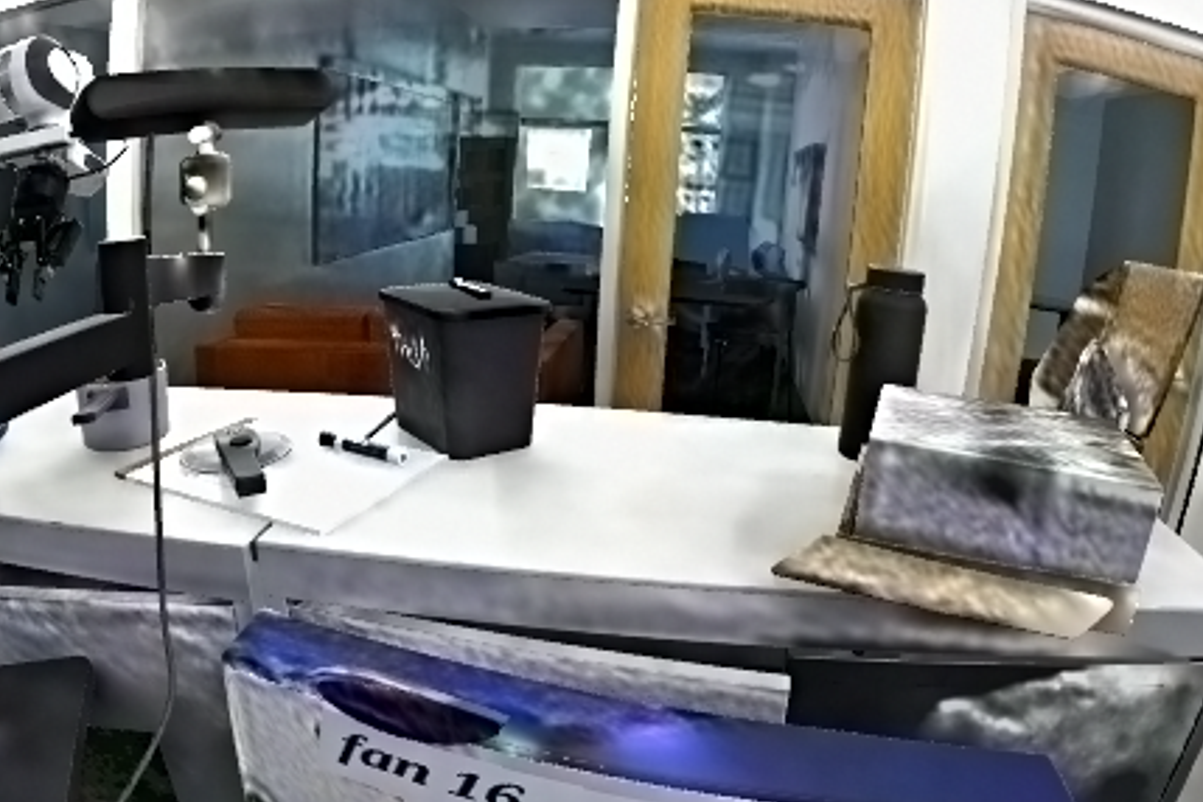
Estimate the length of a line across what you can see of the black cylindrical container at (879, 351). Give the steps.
Real size ≈ 9.7 cm
Opposite edges: (836, 358), (919, 370)
Apparent size = √((919 - 836)² + (370 - 358)²) = 84 px
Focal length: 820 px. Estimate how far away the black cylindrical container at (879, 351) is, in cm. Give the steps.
Depth = focal length · real size / apparent size = 820 · 9.7 / 84 = 94.7 cm
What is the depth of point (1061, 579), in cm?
59.6
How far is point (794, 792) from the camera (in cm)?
47.5
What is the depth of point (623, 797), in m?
0.488
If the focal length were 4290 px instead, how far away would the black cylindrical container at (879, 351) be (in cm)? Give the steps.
Depth = focal length · real size / apparent size = 4290 · 9.7 / 84 = 495.4 cm
